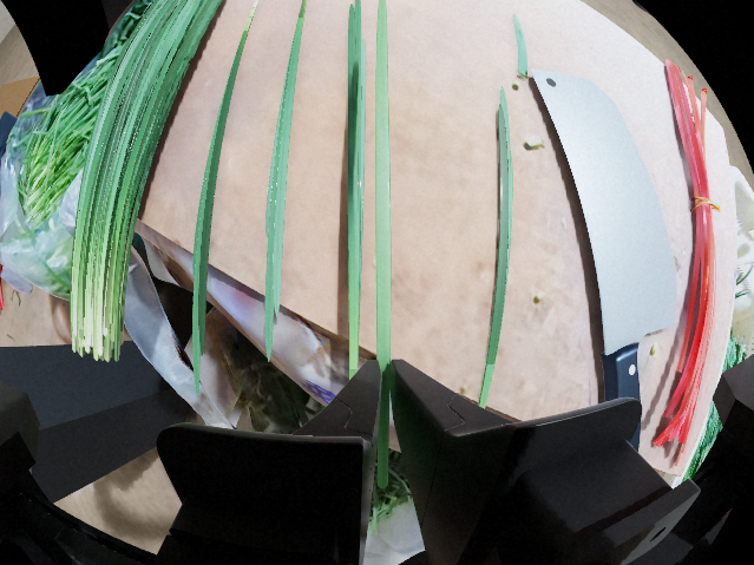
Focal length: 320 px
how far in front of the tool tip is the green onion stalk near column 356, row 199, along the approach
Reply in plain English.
Close to 2.8 in.
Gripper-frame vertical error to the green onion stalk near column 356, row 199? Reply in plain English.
It's 2.4 in up.
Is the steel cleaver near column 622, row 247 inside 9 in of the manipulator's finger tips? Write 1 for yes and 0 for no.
1
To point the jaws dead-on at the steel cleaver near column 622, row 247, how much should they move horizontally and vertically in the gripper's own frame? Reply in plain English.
Go 6.4 in right and 1.6 in up.
